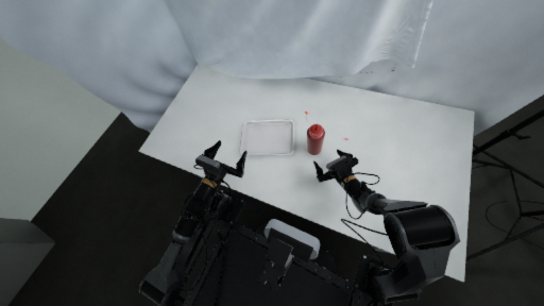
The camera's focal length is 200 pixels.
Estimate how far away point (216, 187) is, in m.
0.631
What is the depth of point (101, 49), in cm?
105.4
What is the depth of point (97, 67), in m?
1.111
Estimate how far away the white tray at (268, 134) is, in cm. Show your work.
Real size ≈ 25.9 cm
Edge pixels: (241, 138), (294, 136)
Size in pixels = √((294 - 241)² + (138 - 136)²) = 53 px
Depth = focal length × real size / size in pixels = 200 × 25.9 / 53 = 97.7 cm
